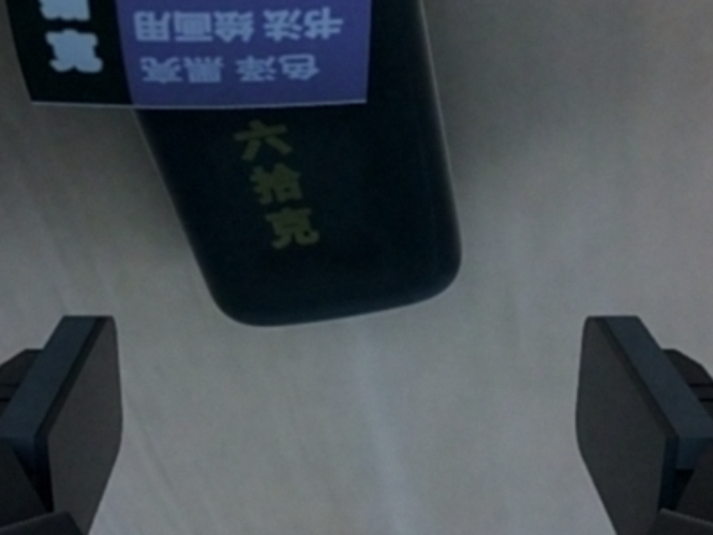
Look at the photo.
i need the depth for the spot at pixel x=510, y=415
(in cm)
It's about 25.9 centimeters away.

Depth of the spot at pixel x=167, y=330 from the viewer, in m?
About 0.235 meters.

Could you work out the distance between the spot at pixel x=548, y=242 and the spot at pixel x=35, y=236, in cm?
Roughly 10.7 centimeters.

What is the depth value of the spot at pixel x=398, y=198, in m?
The depth is 0.172 meters.

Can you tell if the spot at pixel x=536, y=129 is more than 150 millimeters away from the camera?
Yes.

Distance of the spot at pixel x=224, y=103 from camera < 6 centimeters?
No.

